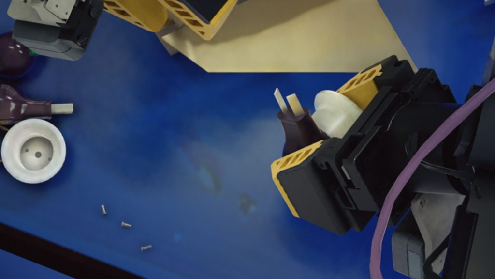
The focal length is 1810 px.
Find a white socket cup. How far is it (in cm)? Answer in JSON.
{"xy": [33, 154], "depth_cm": 138.6}
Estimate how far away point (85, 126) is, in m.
1.390
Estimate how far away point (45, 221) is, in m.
1.382
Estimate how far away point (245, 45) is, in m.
1.282
